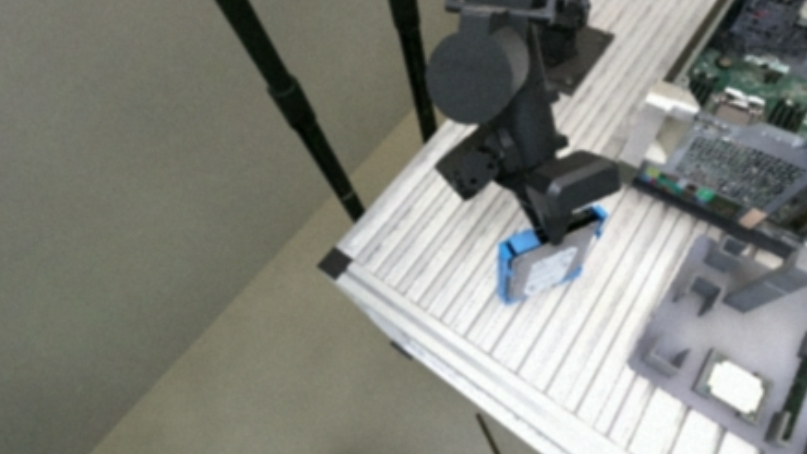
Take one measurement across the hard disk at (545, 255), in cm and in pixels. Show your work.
Actual size ≈ 12.2 cm
Opposite edges: (496, 275), (601, 233)
Apparent size = √((601 - 496)² + (275 - 233)²) = 113 px
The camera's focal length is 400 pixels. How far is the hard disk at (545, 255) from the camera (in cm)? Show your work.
Depth = focal length · actual size / apparent size = 400 · 12.2 / 113 = 43.2 cm
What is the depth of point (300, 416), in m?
1.120
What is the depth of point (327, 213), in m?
1.428
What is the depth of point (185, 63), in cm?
84.0
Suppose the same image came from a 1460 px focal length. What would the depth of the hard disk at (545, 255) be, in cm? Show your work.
Depth = focal length · actual size / apparent size = 1460 · 12.2 / 113 = 157.6 cm
